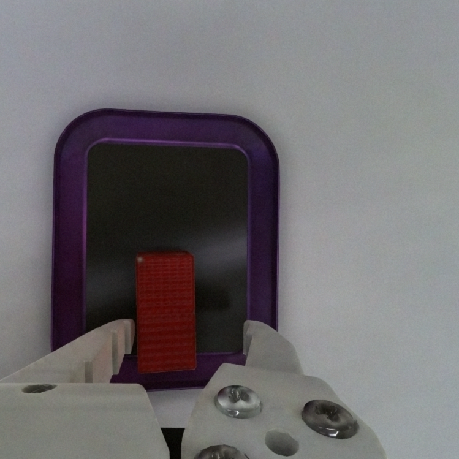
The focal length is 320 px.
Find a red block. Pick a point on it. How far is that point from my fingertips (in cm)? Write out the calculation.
Where the fingertips would meet: at (173, 327), depth: about 11.5 cm
Red block: at (166, 303), depth: about 11.0 cm
Forward = object depth - fingertip depth = 11.0 - 11.5 = -0.5 cm
Right of the fingertips: about -0.2 cm
Down from the fingertips: about -1.0 cm
Straight-line distance = sqrt(forward^2 + right^2 + down^2) = sqrt((-0.5)^2 + (-0.2)^2 + (-1.0)^2) = 1.1 cm
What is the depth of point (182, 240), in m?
0.131
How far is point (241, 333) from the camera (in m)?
0.134
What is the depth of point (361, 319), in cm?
14.3
